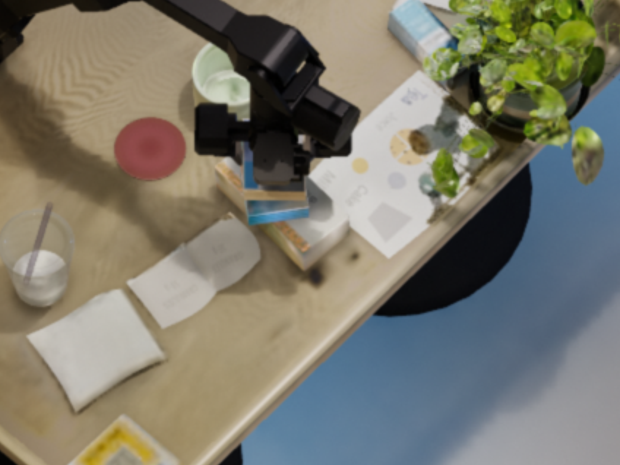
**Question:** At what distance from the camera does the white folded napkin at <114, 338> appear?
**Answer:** 449 centimeters from the camera.

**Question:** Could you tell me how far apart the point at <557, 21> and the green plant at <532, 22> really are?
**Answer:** My estimate is 13 centimeters.

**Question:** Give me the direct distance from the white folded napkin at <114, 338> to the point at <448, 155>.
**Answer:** Just about 46 centimeters.

